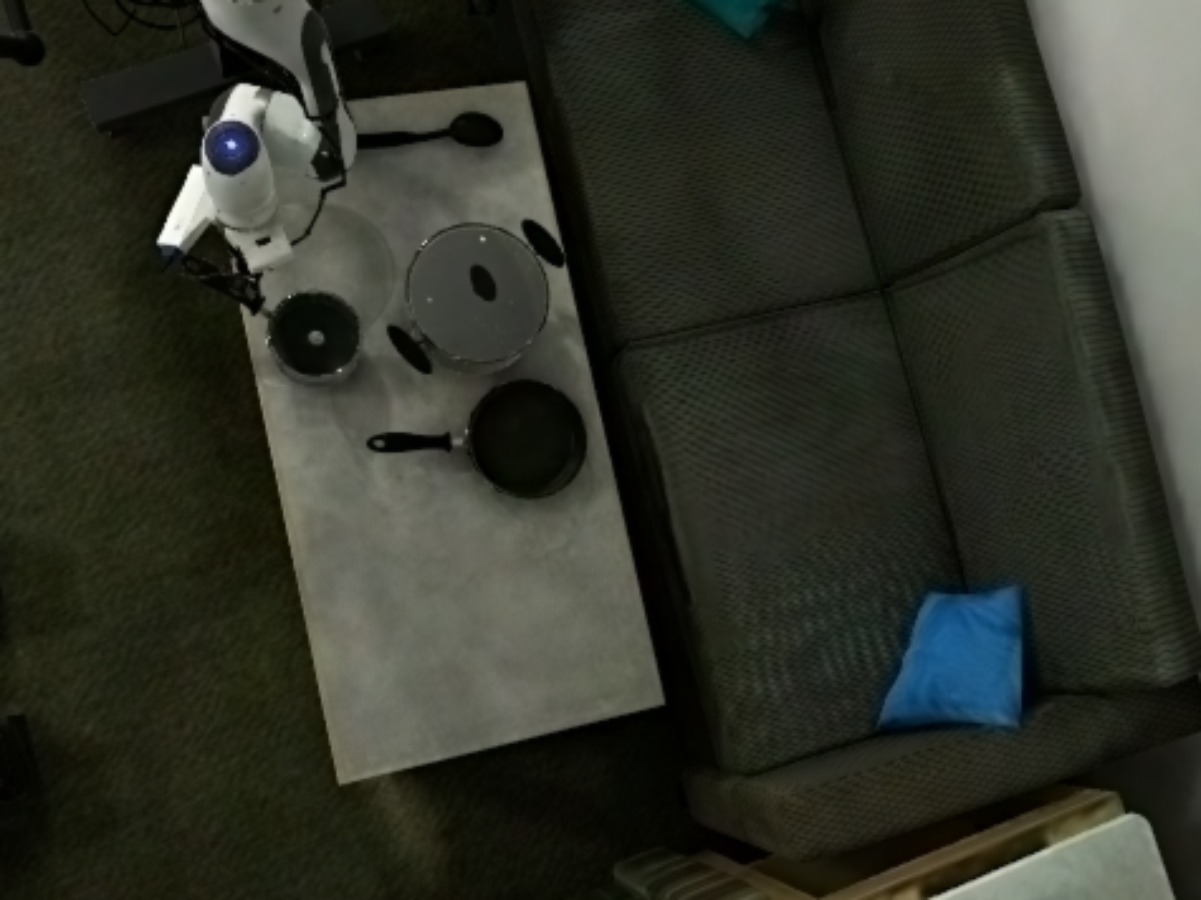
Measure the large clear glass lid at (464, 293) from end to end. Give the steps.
Actual size ≈ 23.4 cm
Opposite edges: (404, 293), (548, 293)
Apparent size = 548 - 404 = 144 px
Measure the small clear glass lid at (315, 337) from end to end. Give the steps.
Actual size ≈ 15.3 cm
Opposite edges: (280, 302), (348, 370)
Apparent size = sqrt((348 - 280)^2 + (370 - 302)^2) = 96 px
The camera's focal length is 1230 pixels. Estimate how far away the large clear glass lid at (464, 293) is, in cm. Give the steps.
Distance from the camera = focal length * actual size / apparent size = 1230 * 23.4 / 144 = 199.9 cm
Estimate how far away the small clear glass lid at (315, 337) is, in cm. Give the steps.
Distance from the camera = focal length * actual size / apparent size = 1230 * 15.3 / 96 = 196.0 cm
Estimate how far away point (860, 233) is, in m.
2.346
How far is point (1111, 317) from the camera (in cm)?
205.9
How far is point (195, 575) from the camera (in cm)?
237.8
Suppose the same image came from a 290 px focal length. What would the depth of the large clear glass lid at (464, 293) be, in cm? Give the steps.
Distance from the camera = focal length * actual size / apparent size = 290 * 23.4 / 144 = 47.1 cm
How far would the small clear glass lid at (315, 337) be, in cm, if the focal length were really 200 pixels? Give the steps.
Distance from the camera = focal length * actual size / apparent size = 200 * 15.3 / 96 = 31.9 cm
